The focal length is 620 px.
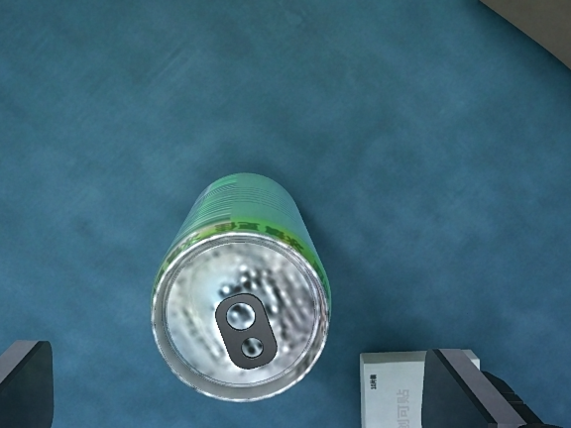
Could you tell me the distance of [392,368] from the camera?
0.33m

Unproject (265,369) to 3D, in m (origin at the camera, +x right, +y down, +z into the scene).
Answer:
(-0.006, 0.049, 0.196)

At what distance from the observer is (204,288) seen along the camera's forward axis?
190 mm

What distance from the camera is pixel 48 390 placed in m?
0.14

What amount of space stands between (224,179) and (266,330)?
124 mm

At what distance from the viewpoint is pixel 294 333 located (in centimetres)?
19.3

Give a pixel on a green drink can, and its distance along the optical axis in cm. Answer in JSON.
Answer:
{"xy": [264, 302], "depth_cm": 19.2}

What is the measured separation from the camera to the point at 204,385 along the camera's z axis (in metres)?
0.19

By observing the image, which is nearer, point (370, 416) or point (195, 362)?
point (195, 362)

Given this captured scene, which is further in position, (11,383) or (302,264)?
(302,264)

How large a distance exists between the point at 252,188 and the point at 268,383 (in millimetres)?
91

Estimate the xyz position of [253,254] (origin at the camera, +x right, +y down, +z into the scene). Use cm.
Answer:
(-1.0, 1.2, 18.8)

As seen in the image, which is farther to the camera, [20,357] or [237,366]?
[237,366]

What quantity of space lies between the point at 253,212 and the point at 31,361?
9.4 cm

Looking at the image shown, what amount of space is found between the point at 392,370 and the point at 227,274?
17.4cm

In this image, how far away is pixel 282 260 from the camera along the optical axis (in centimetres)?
18.9

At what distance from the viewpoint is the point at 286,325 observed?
193 mm

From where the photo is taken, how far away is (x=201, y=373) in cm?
19.4
